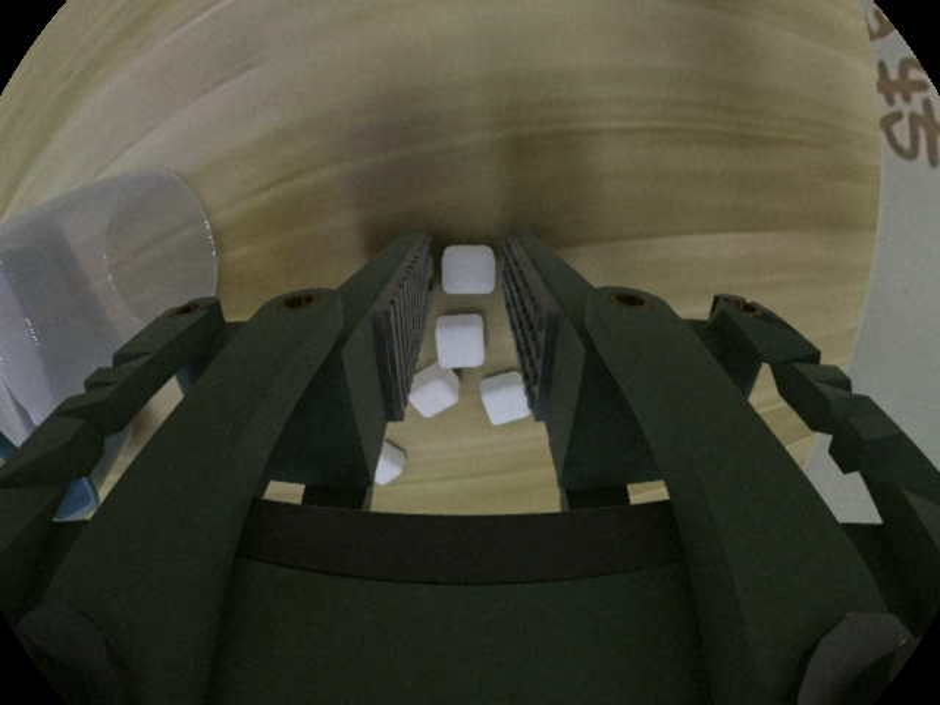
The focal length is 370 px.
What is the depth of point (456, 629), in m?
0.015
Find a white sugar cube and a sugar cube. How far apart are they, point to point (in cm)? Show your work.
White sugar cube: at (470, 270), depth ~ 10.8 cm
Sugar cube: at (457, 345), depth ~ 12.3 cm
Gap across the image ~ 2.2 cm
Depth gap = 12.3 - 10.8 = 1.5 cm
Distance = sqrt(gap across the image**2 + depth gap**2) = sqrt(2.2**2 + 1.5**2) = 2.7 cm
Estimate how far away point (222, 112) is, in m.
0.092
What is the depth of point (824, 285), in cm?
12.2
